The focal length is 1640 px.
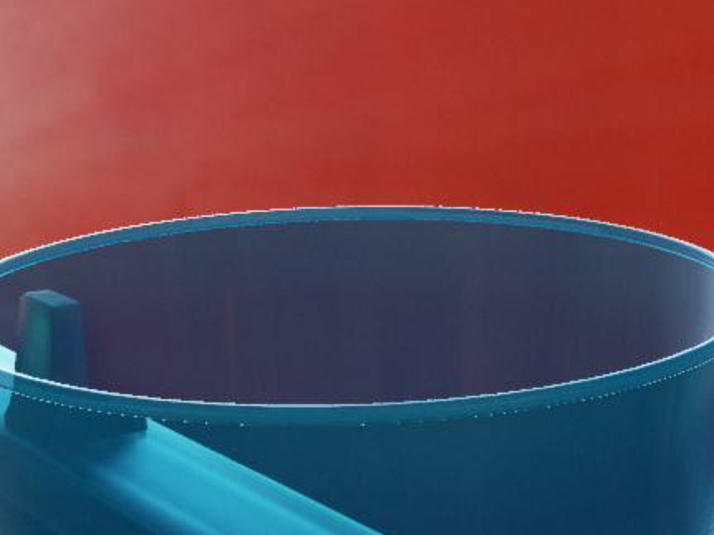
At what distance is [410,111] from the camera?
56.9cm

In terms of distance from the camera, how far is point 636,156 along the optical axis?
0.479 m

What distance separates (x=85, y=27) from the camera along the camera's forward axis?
0.767m

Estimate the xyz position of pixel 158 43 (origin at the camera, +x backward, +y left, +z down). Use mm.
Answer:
(-712, 85, -96)

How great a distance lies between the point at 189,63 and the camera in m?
0.691

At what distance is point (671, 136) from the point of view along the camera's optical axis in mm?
466

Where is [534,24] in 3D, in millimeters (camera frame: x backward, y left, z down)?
(-509, -56, -76)

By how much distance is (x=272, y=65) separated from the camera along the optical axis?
2.095 ft

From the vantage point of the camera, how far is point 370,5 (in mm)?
581

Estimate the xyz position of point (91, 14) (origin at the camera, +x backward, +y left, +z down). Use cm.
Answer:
(-76.0, 12.1, -11.6)

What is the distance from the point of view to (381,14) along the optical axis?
22.65 inches

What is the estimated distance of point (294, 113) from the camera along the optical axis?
630 millimetres
